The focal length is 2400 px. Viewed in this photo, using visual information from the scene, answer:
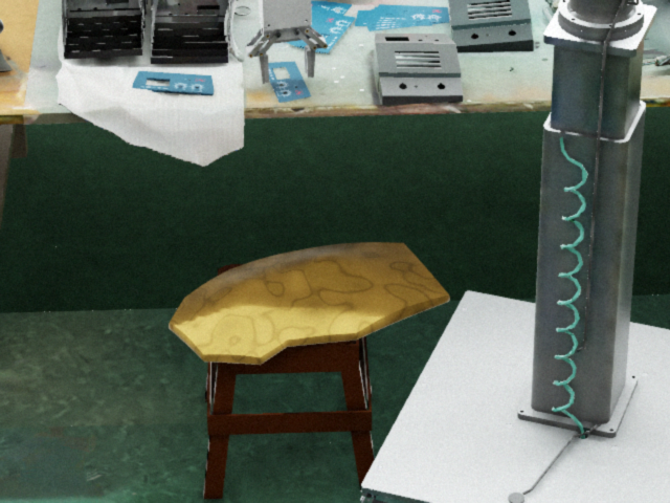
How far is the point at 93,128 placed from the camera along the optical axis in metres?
5.789

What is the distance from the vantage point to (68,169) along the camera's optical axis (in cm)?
563.7

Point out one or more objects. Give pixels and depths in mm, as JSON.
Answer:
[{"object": "dark grey casing", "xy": [406, 77], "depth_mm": 4403}, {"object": "yellow flat slab", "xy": [353, 280], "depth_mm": 4549}]

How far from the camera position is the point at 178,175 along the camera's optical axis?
18.404 ft

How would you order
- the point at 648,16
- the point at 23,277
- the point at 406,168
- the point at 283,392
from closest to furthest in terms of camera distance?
the point at 648,16 → the point at 283,392 → the point at 23,277 → the point at 406,168

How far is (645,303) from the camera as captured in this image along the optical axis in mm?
5166

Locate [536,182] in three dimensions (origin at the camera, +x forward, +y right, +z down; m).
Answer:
(5.569, 0.467, -0.159)

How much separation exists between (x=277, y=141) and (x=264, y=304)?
4.210 ft

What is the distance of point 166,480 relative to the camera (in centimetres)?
468.7

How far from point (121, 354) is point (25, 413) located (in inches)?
10.53

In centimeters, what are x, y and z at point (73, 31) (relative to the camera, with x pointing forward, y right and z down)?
(451.5, -49.1, -41.2)

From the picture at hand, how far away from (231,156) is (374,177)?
1.144 ft

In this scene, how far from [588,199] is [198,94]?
85.4cm

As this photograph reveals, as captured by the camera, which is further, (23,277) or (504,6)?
(23,277)

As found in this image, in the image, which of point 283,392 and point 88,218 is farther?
point 88,218

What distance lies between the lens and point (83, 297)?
5.205m

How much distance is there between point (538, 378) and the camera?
13.526 ft

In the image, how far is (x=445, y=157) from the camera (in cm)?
566.4
